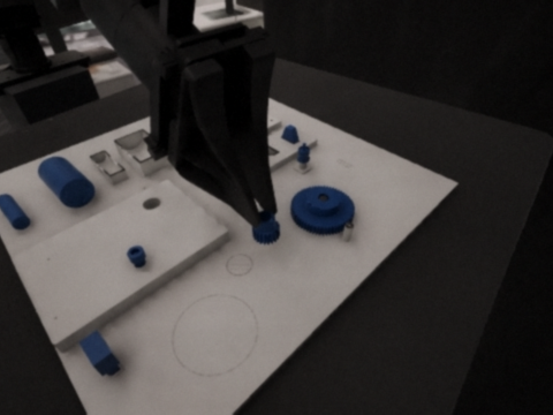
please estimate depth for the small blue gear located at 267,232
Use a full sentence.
Along the camera's viewing axis, the small blue gear located at 267,232 is 25.9 centimetres out.

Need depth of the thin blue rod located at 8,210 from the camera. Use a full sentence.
The camera is separated from the thin blue rod located at 8,210 by 31.8 centimetres.

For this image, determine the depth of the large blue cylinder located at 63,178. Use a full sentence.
The large blue cylinder located at 63,178 is at a depth of 32.4 centimetres.

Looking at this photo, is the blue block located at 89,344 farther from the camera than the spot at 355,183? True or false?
False.

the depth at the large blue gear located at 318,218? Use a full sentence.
Seen from the camera, the large blue gear located at 318,218 lies at a depth of 31.3 centimetres.

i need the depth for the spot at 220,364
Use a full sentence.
The photo places the spot at 220,364 at a depth of 22.5 centimetres.

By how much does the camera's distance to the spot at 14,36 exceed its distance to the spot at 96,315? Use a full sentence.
Along the optical axis, the spot at 14,36 is offset behind the spot at 96,315 by 33.3 centimetres.

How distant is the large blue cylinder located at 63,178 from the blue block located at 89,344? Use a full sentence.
The 3D distance between the blue block located at 89,344 and the large blue cylinder located at 63,178 comes to 18.6 centimetres.

